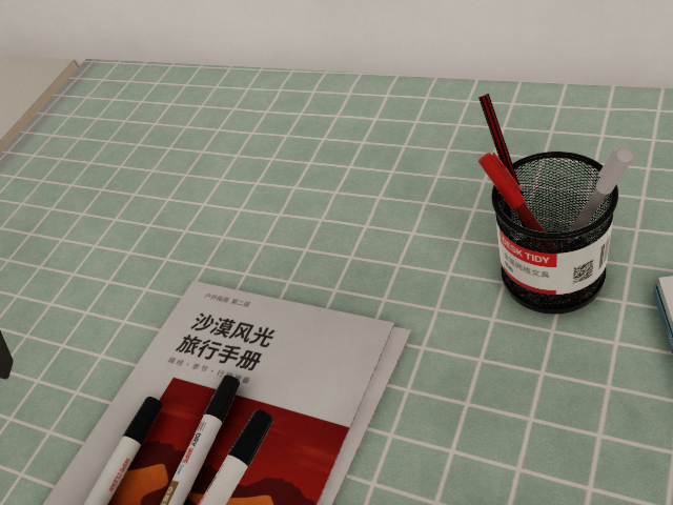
> Along the viewing direction, how far away is the long dark red rod at (494,128)?
I'd estimate 51.2 centimetres.
> i need the depth for the white booklet at (330,488)
Close to 49.4 centimetres.
> distance camera the red capped pen at (509,183)
Around 51.0 centimetres.
> What's the range from the camera to the black mesh pen holder at (543,280)?
Depth: 51.9 centimetres.
> I need to know which of the spot at (658,325) and the spot at (233,118) is farther from the camera.
The spot at (233,118) is further away.
> between the spot at (291,235) and the black capped white marker at (116,467) which is further from camera
The spot at (291,235) is more distant.
> Judge whether the spot at (222,427) lies more than 70 centimetres away from the camera.
no
